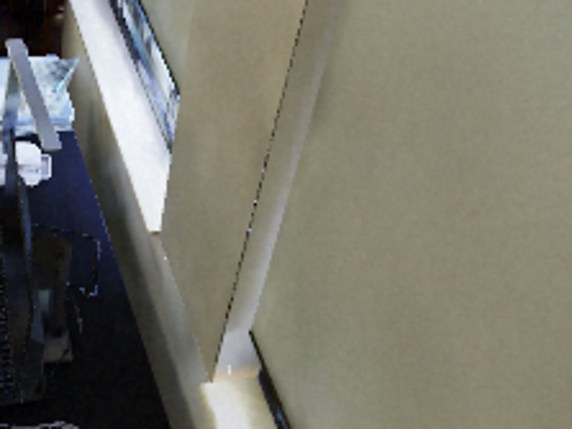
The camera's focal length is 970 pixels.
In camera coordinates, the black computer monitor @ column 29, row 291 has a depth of one hundred eighty-four centimetres.
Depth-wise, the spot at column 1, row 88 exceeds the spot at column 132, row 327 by forty-eight centimetres.
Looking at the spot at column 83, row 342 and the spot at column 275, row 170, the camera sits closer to the spot at column 275, row 170.
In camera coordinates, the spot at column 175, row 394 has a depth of two hundred fifty-two centimetres.
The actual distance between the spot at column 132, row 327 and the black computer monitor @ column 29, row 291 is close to fifty-two centimetres.
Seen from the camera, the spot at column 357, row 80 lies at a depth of one hundred fifty-three centimetres.
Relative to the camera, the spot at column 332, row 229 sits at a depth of one hundred sixty-seven centimetres.
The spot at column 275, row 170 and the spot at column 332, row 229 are nineteen centimetres apart.
